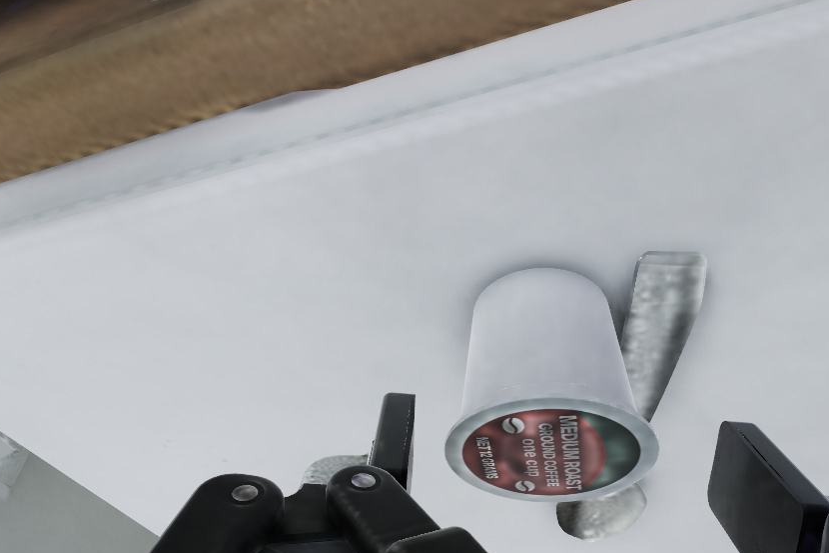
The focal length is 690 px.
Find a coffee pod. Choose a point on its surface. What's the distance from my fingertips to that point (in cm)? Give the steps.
Where the fingertips would meet: at (556, 428), depth ≈ 16.7 cm
Coffee pod: at (559, 331), depth ≈ 16.1 cm
Ahead = object depth - fingertip depth = 16.1 - 16.7 = -0.6 cm
Right of the fingertips ≈ 0.0 cm
Down from the fingertips ≈ -2.4 cm
Total distance = sqrt(ahead^2 + right^2 + down^2) = sqrt((-0.6)^2 + 0.0^2 + (-2.4)^2) = 2.5 cm
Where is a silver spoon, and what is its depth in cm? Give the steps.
Position in the image: (668, 330)
Edges: (623, 327), (687, 339)
Span in the image = sqrt((687 - 623)^2 + (339 - 327)^2) = 65 px
Physical span ≈ 1.8 cm
Distance = focal length * physical span / span in the image = 690 * 1.8 / 65 = 19.1 cm
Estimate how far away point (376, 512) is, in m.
0.106
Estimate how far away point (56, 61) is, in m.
0.185
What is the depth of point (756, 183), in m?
0.155
